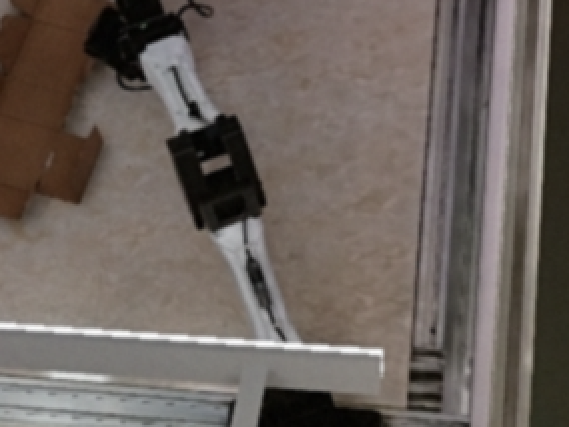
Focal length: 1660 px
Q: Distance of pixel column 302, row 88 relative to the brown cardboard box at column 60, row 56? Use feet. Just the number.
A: 1.2
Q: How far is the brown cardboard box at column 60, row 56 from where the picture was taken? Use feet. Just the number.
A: 7.9
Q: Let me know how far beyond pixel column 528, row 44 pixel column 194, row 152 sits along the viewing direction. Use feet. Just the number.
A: 1.9
